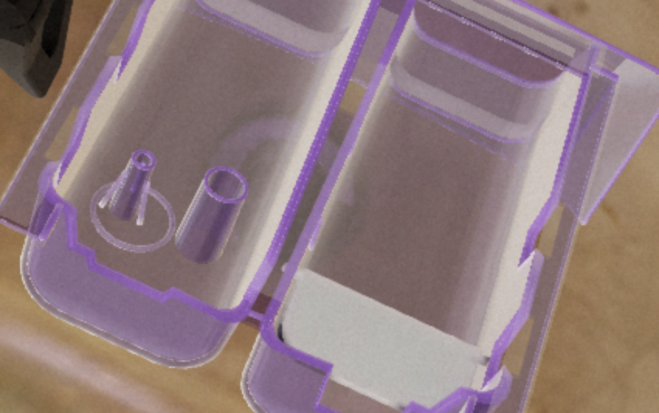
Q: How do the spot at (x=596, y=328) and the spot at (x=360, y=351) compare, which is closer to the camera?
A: spot at (x=360, y=351)
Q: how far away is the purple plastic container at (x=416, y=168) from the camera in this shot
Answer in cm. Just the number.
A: 82
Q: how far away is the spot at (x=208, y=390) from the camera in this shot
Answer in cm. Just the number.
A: 79
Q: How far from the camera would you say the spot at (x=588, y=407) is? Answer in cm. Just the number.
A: 86
